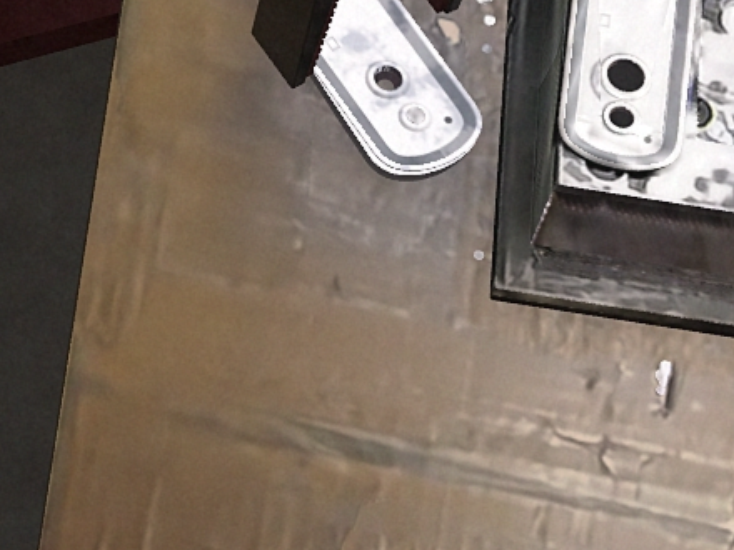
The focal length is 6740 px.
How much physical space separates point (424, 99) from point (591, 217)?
0.236 ft

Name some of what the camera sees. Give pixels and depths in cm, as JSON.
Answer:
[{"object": "metal block", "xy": [714, 4], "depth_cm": 203.6}, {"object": "white plate", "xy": [364, 10], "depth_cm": 204.3}]

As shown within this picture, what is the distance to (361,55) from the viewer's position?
6.673 feet

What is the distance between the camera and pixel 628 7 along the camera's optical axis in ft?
6.600

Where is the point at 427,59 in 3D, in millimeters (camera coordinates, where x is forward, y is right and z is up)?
(2038, 18, 65)

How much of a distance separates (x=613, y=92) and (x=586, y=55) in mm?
16

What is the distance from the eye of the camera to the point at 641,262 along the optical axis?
6.597ft

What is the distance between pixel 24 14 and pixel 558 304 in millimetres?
890

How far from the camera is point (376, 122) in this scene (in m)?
2.023

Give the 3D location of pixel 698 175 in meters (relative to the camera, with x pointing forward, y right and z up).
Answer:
(1.989, 0.098, 0.029)

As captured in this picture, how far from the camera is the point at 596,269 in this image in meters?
2.007

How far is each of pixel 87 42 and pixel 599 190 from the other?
36.41 inches

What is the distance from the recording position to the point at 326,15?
1.983 m

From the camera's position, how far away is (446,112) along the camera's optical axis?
79.90 inches

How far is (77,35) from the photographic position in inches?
113.11
